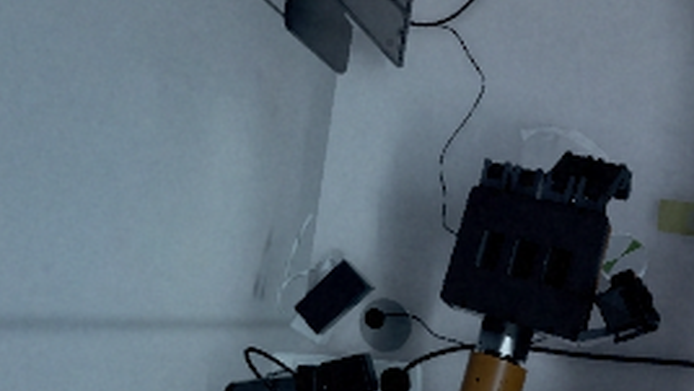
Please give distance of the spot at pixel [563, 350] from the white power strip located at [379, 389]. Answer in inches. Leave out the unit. 9.1
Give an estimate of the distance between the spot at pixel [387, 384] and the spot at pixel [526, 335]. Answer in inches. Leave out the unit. 14.2
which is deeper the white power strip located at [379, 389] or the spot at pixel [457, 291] white power strip located at [379, 389]
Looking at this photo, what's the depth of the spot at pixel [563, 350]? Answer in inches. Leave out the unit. 44.8
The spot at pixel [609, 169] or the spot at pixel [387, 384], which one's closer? spot at pixel [609, 169]
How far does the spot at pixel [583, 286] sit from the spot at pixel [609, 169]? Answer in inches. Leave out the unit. 4.9
